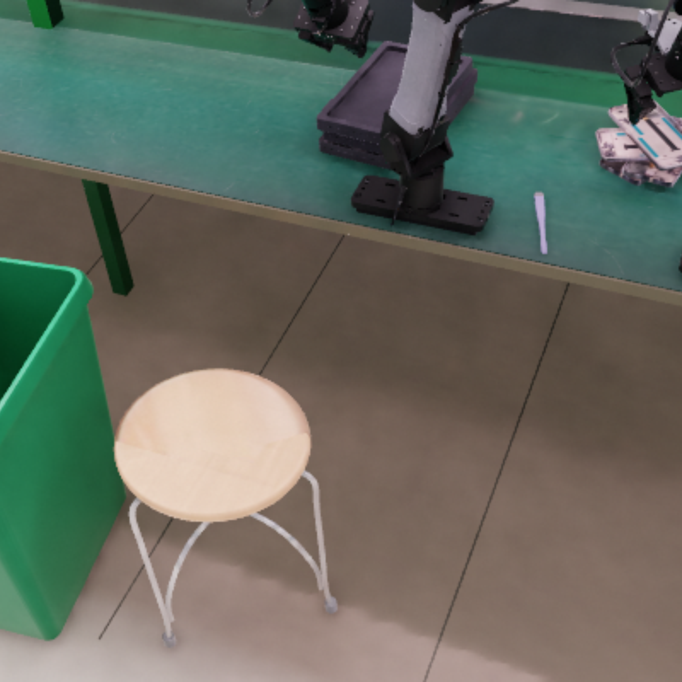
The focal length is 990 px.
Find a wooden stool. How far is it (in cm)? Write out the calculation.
Pixel: (183, 471)
Endpoints: (129, 520), (316, 480)
Size in pixels = √((316 − 129)² + (520 − 480)²) = 191 px
Actual size ≈ 29.9 cm
Distance from the camera = focal length × actual size / size in pixels = 990 × 29.9 / 191 = 155.0 cm
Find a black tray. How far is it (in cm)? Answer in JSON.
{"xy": [326, 149], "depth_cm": 156.6}
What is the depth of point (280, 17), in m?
1.906
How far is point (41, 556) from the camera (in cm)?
169.1
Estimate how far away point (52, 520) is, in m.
1.704
